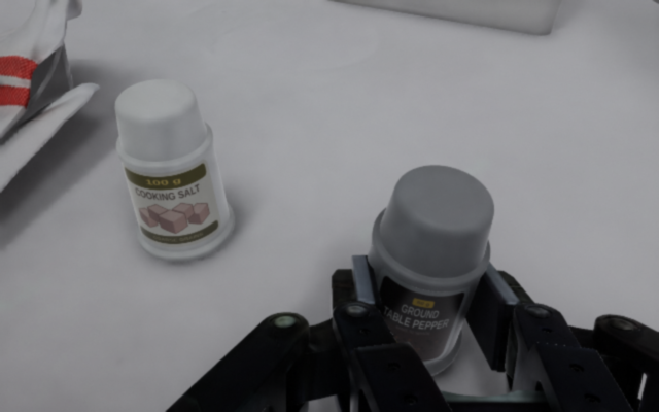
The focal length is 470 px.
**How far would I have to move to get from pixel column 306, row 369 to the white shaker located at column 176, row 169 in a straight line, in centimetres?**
About 9.8 centimeters.

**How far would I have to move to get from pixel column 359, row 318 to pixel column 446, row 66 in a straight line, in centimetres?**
About 28.1 centimeters.

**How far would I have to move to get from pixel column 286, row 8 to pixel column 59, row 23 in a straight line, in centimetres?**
About 22.6 centimeters.

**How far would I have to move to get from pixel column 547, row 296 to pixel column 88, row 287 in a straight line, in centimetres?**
About 19.4 centimeters.

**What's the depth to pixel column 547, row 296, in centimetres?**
About 20.2 centimeters.

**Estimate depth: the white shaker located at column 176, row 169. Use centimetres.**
About 17.8 centimeters.

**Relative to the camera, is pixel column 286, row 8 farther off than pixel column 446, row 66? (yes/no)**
Yes.

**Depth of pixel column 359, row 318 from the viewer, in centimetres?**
About 11.8 centimeters.

